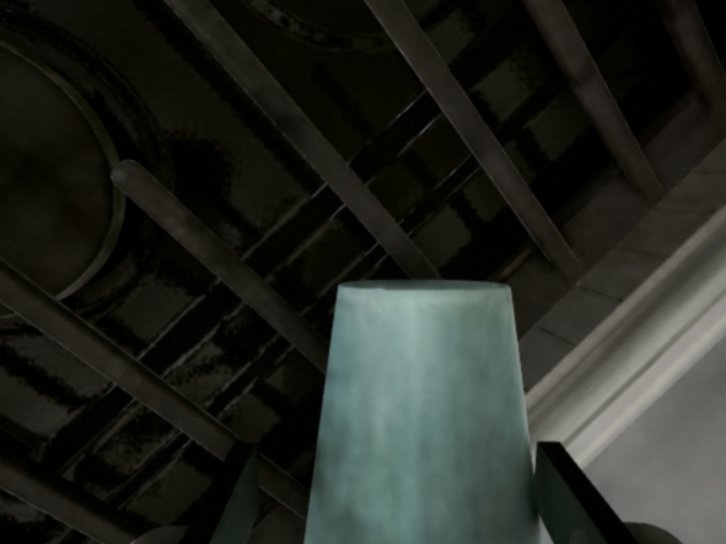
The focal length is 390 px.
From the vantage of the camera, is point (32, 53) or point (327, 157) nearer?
point (327, 157)

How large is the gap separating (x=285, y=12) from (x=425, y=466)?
0.19 meters

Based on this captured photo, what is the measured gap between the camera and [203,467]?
0.608 ft

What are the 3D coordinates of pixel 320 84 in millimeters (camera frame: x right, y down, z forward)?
(-20, -90, 190)

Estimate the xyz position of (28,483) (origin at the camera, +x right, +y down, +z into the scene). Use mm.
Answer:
(-114, 73, 136)

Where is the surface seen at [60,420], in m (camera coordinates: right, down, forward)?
(-0.148, 0.073, 0.195)

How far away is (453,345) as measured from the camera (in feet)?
0.33

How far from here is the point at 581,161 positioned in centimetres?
19.7

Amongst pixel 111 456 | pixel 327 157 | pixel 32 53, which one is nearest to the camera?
pixel 327 157

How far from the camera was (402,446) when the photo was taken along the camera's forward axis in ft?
0.32

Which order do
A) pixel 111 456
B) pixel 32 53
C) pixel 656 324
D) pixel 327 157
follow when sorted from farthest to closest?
pixel 656 324 > pixel 111 456 > pixel 32 53 > pixel 327 157

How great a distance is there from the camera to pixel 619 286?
0.27 m

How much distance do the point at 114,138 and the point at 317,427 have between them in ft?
0.53

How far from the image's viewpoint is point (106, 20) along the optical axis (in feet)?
0.55

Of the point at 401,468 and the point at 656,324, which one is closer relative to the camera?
the point at 401,468

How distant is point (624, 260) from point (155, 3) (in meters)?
0.32

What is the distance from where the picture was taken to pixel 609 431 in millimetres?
197

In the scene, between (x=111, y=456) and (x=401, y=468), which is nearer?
(x=401, y=468)

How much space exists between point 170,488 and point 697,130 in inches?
11.46

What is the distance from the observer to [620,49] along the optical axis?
7.44 inches

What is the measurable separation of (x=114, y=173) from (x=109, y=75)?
7.5 cm

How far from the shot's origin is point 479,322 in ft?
0.33

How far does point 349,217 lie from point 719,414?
19.3cm
